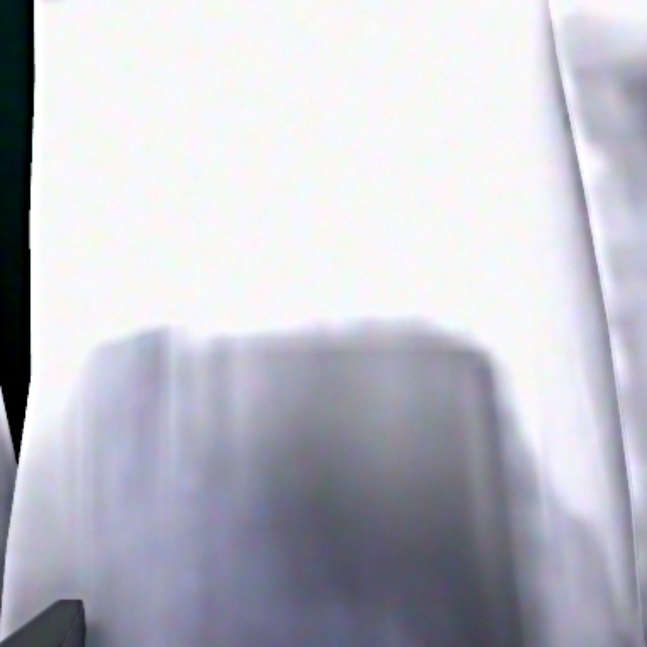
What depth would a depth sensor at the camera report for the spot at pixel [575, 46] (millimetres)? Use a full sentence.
As far as I can tell, the spot at pixel [575, 46] is 158 mm from the camera.
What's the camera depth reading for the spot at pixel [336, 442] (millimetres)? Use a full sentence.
From the viewpoint of this photo, the spot at pixel [336, 442] is 121 mm away.
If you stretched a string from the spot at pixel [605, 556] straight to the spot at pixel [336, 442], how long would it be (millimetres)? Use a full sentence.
The spot at pixel [605, 556] and the spot at pixel [336, 442] are 32 mm apart.
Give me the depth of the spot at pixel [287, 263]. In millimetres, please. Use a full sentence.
In camera coordinates, the spot at pixel [287, 263] has a depth of 130 mm.
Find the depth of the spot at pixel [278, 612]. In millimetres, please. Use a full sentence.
The distance between the lens and the spot at pixel [278, 612] is 112 mm.
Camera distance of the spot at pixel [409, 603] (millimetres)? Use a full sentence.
Relative to the camera, the spot at pixel [409, 603] sits at a depth of 113 mm.
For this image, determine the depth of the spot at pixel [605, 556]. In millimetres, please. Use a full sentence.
In this image, the depth of the spot at pixel [605, 556] is roughly 126 mm.
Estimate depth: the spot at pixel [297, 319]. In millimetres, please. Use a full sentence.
The distance from the camera to the spot at pixel [297, 319] is 127 mm.
